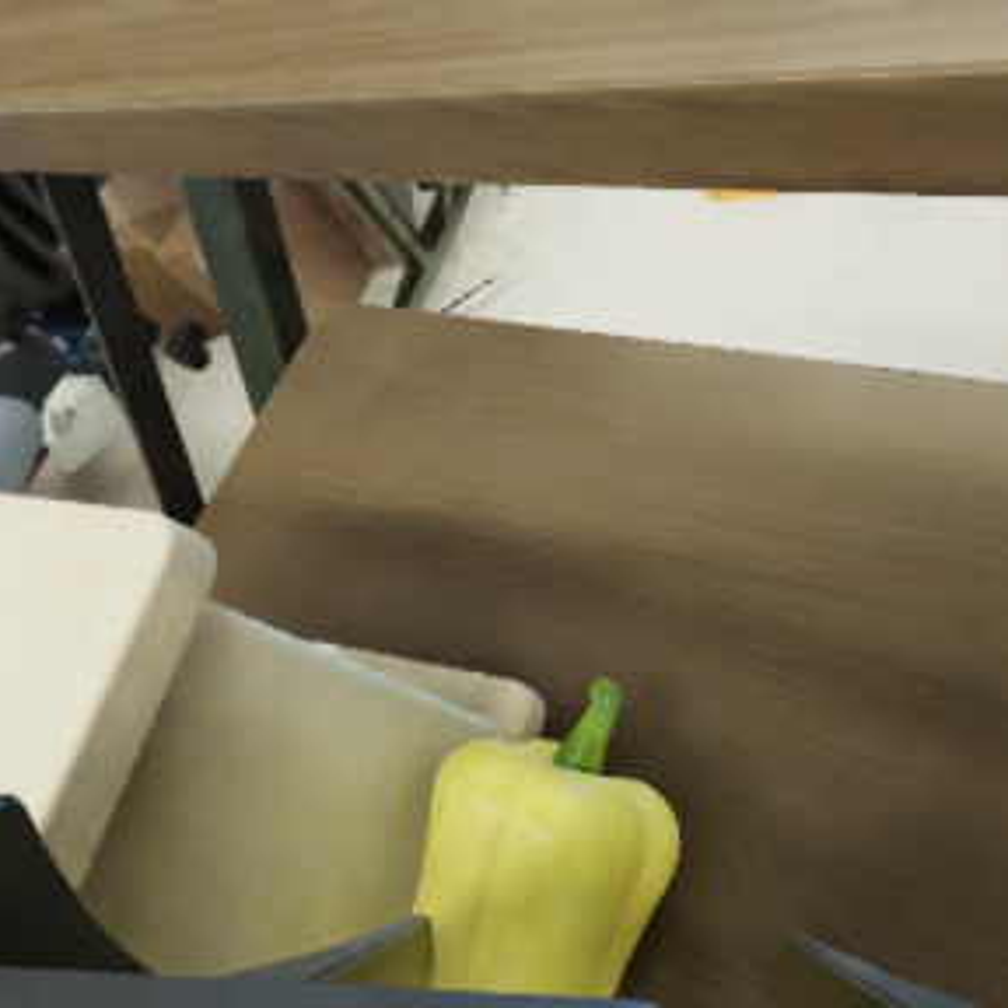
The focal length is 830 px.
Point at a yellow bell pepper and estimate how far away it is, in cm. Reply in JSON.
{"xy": [519, 827], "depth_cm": 14.6}
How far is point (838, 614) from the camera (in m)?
0.188
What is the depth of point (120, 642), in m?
0.105
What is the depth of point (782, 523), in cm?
20.3
